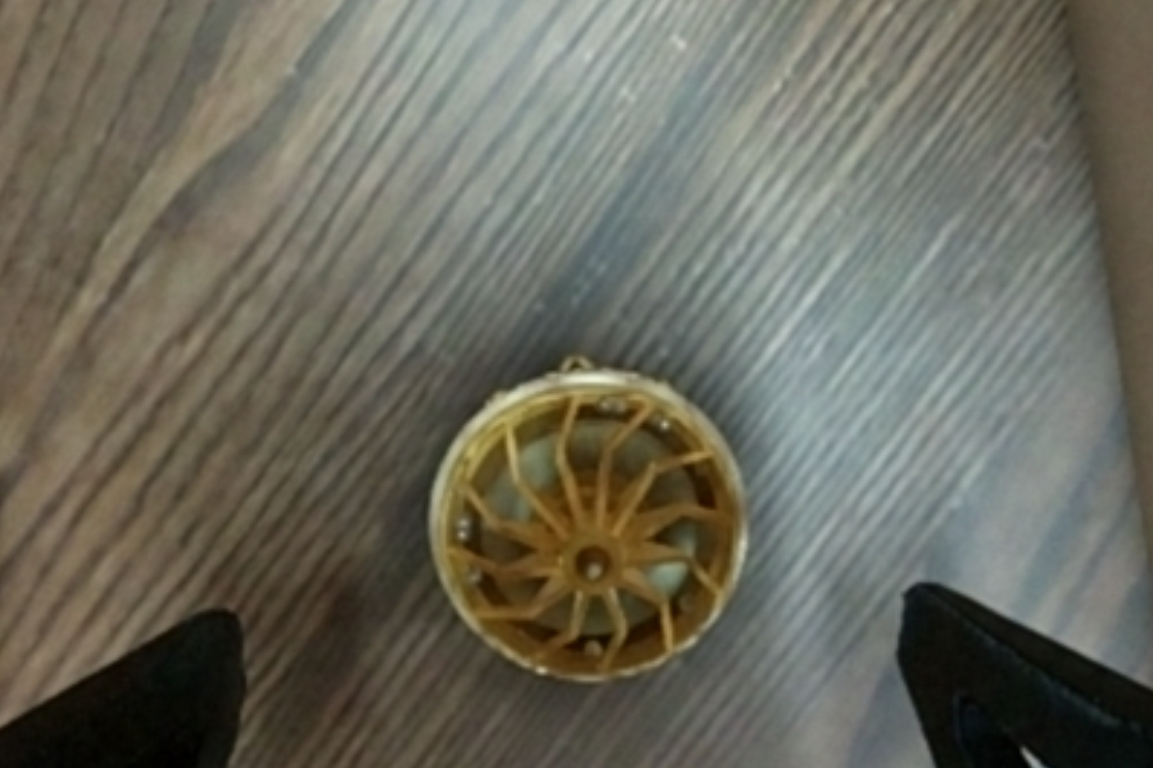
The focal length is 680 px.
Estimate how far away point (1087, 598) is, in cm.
13.5
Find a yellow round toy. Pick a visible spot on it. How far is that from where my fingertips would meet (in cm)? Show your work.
Where the fingertips would meet: pixel (577, 636), depth ≈ 9.4 cm
Yellow round toy: pixel (604, 497), depth ≈ 9.9 cm
Forward = object depth - fingertip depth = 9.9 - 9.4 = 0.5 cm
Right of the fingertips ≈ 0.4 cm
Down from the fingertips ≈ -1.8 cm
Total distance = √(forward² + right² + down²) = √(0.5² + 0.4² + (-1.8)²) = 1.9 cm
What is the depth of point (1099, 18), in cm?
11.5
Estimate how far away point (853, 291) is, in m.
0.128
